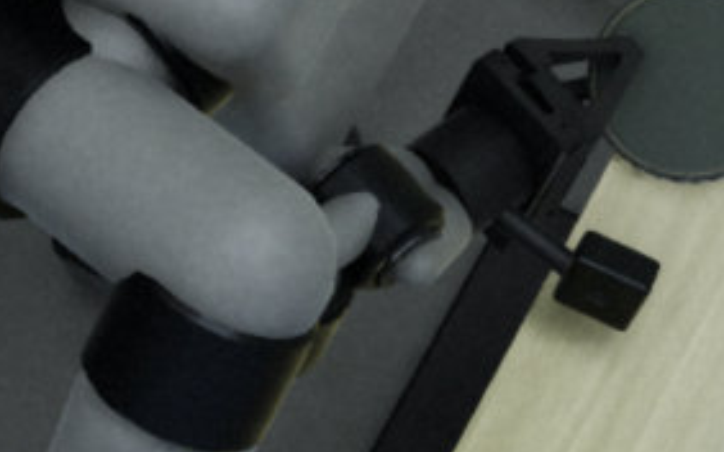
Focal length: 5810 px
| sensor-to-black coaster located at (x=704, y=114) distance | 2.96m |
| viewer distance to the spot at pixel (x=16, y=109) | 2.51m |
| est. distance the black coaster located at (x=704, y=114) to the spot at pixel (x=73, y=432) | 0.56m |
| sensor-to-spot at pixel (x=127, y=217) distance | 2.48m |
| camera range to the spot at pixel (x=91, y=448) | 2.51m |
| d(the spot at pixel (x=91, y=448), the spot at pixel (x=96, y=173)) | 0.12m |
